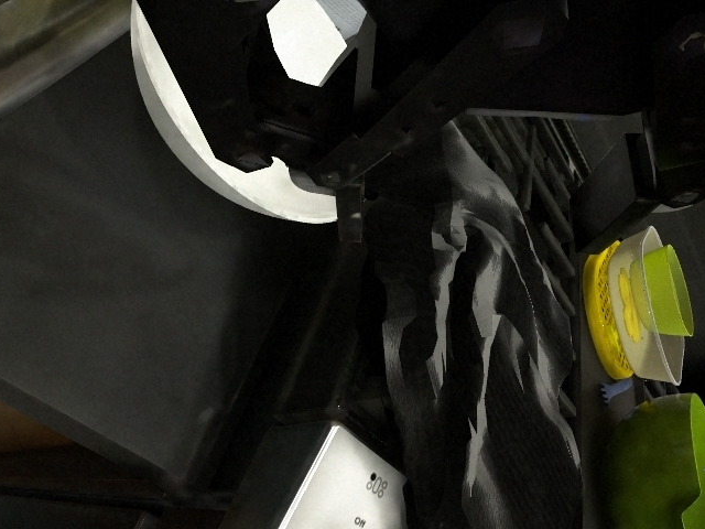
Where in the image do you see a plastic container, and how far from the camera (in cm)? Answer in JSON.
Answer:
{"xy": [631, 303], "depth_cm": 51.1}

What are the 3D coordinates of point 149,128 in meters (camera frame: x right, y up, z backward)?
(-0.122, 0.082, -0.298)

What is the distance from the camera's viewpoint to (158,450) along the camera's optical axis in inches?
9.90

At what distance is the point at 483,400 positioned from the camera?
0.286 m

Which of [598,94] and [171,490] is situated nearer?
[598,94]

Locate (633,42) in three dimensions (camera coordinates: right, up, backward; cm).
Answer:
(4.5, 3.5, -7.7)

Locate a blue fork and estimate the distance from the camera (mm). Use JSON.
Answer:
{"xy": [624, 385], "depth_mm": 584}

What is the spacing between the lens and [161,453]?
252 mm

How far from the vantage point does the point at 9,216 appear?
22.9 cm

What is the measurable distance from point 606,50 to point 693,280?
937mm

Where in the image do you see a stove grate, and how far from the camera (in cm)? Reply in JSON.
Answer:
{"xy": [557, 260], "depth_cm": 53.2}

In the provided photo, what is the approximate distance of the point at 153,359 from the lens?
0.262 meters

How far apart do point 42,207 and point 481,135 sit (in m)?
0.352

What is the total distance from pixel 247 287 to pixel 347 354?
0.303ft

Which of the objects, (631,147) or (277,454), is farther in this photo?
(277,454)

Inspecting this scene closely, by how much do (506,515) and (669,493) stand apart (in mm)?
187

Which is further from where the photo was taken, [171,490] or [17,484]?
[17,484]

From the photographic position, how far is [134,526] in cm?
29.1

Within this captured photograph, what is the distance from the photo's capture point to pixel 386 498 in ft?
0.842

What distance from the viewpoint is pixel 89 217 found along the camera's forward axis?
257 mm
